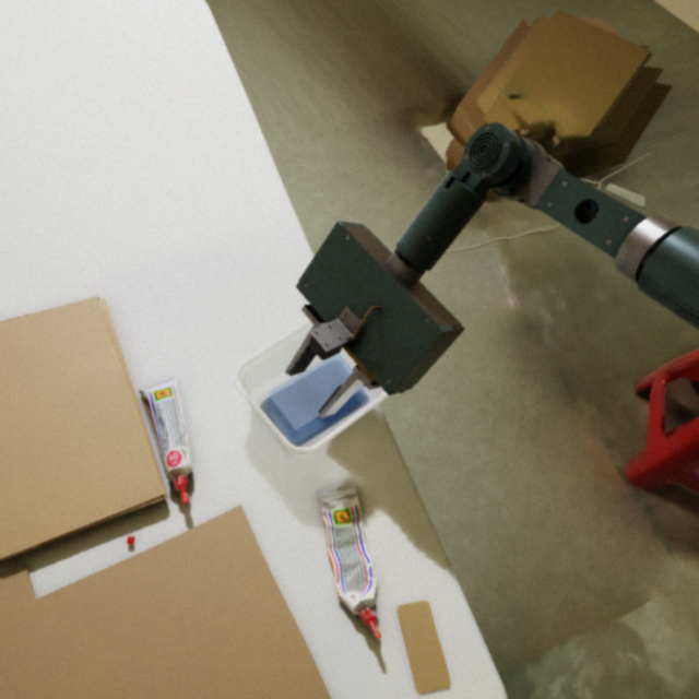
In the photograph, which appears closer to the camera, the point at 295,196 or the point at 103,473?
the point at 103,473

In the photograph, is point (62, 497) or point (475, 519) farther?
point (475, 519)

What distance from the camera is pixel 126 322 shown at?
651mm

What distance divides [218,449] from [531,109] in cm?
172.7

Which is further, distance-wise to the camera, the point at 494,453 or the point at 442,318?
the point at 494,453

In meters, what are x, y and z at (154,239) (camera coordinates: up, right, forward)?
(0.139, -0.246, 0.721)

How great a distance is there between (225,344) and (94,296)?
0.165m

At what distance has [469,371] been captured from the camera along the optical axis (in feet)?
5.234

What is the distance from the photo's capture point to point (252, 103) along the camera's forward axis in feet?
6.907

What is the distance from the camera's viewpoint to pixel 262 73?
2.211m

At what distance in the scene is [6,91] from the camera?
0.833 metres

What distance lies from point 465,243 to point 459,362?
46.7cm

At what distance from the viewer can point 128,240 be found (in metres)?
0.715

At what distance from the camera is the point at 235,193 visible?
2.571 feet

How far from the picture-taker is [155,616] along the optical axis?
494mm

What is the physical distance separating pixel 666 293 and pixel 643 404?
4.611 feet

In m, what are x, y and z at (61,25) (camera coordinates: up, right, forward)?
(0.531, -0.472, 0.936)

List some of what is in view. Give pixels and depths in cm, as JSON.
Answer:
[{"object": "red stool", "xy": [680, 462], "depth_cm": 134.1}, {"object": "white glue tube", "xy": [344, 502], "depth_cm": 56.5}, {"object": "small brown cardboard rectangle", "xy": [416, 637], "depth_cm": 51.4}]
